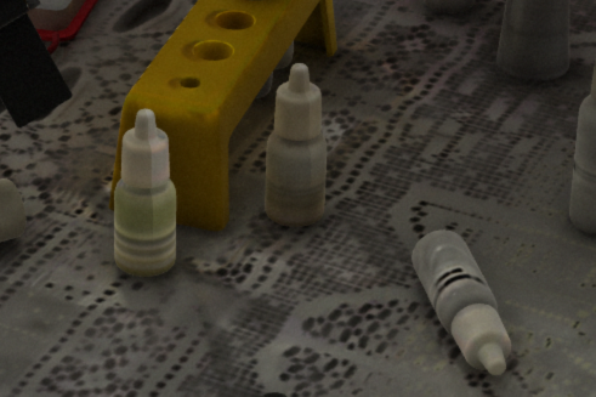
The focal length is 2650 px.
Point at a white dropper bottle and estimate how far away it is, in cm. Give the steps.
Pixel: (304, 164)
Edge pixels: (266, 178), (325, 180)
Size in pixels = √((325 - 266)² + (180 - 178)²) = 59 px
True size ≈ 2.3 cm
Depth = focal length · true size / size in pixels = 2650 · 2.3 / 59 = 103.3 cm
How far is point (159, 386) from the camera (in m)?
0.953
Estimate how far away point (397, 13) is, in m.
1.199
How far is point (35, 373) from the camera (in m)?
0.960
